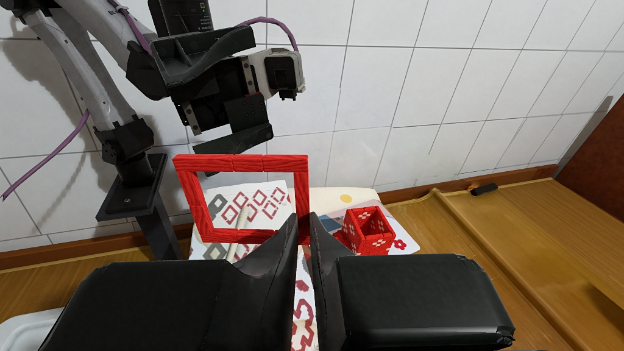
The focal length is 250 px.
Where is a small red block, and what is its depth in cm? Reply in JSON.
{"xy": [223, 237], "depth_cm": 16.0}
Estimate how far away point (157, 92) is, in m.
0.360
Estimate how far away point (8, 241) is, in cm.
73.2
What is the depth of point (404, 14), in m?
0.697
